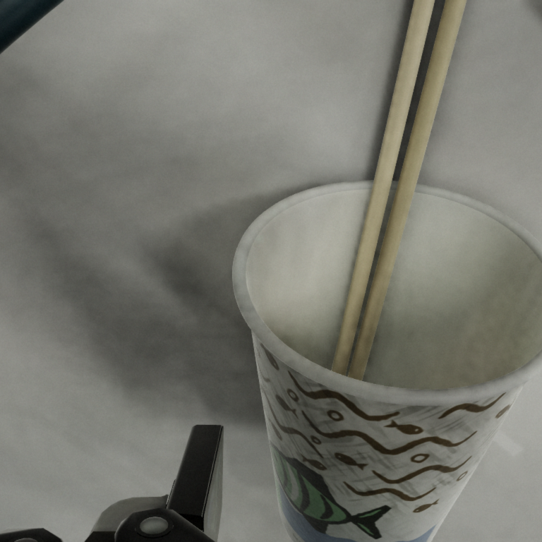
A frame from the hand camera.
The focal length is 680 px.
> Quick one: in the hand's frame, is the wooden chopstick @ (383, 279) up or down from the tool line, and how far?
1.1 inches up
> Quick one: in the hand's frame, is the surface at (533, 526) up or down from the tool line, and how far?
3.9 inches down
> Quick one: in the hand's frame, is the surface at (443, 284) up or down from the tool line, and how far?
1.1 inches up
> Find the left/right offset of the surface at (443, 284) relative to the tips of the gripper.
1.0 inches to the right
